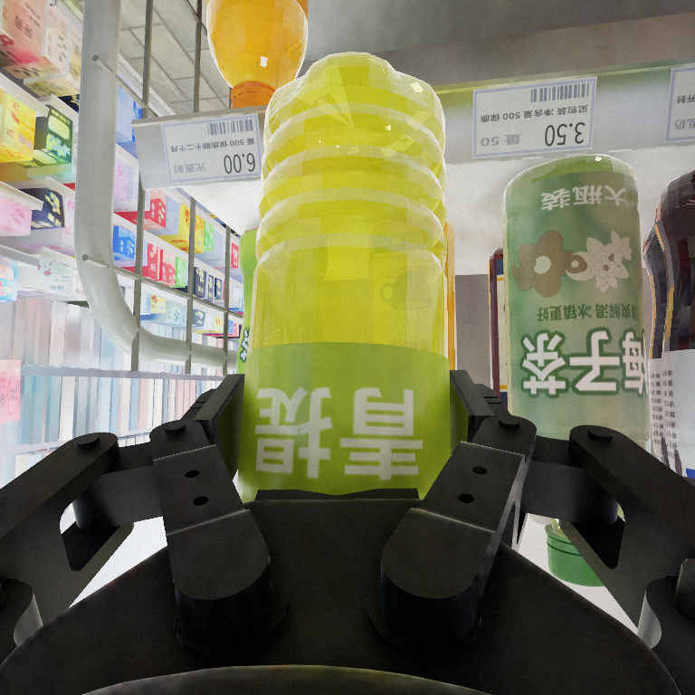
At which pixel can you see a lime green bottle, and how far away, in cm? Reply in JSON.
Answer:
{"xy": [315, 361], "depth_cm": 11.7}

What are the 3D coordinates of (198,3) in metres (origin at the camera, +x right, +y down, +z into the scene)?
(-0.098, -0.227, 0.301)

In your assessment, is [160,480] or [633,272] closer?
[160,480]

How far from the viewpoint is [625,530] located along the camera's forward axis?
85 mm

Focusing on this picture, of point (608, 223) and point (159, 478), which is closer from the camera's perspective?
point (159, 478)

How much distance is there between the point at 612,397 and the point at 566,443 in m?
0.114

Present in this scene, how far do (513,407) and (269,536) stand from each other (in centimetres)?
18.4

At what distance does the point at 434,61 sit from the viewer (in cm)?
48.7

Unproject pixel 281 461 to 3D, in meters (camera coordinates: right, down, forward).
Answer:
(-0.017, 0.029, 0.115)

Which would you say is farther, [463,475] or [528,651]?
[463,475]

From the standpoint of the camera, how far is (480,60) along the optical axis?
1.569 ft

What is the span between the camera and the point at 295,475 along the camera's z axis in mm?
113

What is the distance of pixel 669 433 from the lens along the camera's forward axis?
24.4cm

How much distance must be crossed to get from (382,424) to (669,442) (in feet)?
0.689

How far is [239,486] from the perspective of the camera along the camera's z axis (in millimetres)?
129

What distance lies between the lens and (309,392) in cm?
11.6

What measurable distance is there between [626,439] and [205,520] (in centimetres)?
8.8

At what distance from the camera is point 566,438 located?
206 millimetres
